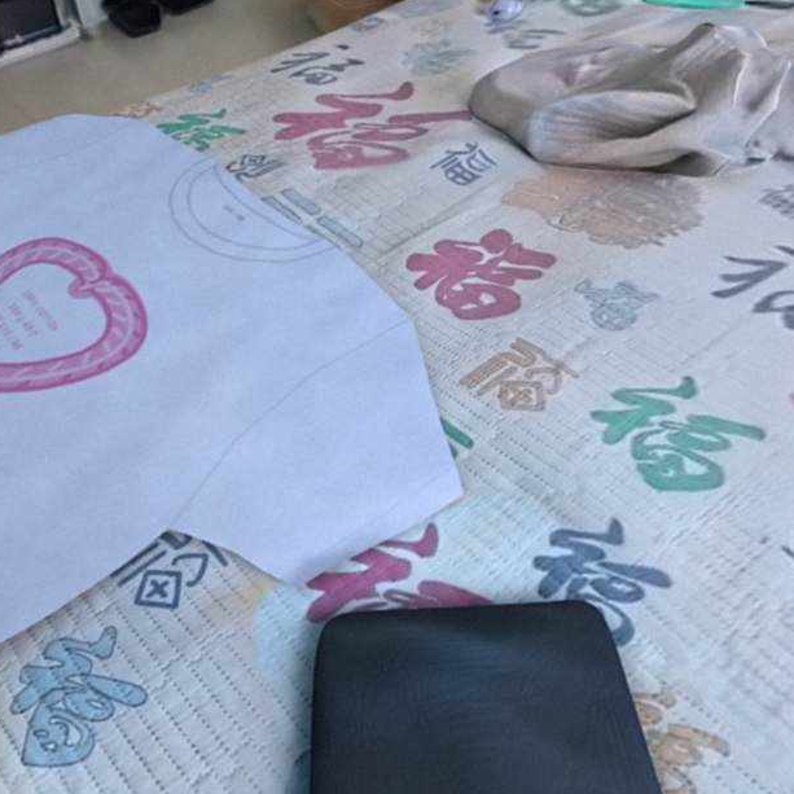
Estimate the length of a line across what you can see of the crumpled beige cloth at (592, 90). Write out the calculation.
Physical span ~ 28.3 cm
Edge pixels: (476, 82), (776, 105)
Span in pixels = sqrt((776 - 476)**2 + (105 - 82)**2) = 301 px
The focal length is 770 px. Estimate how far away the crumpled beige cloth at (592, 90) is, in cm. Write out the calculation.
Depth = focal length * physical span / span in pixels = 770 * 28.3 / 301 = 72.4 cm
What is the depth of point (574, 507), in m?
0.485
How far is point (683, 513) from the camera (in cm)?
47.6
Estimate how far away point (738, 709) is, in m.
0.403
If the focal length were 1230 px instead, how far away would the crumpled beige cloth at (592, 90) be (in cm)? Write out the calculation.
Depth = focal length * physical span / span in pixels = 1230 * 28.3 / 301 = 115.6 cm
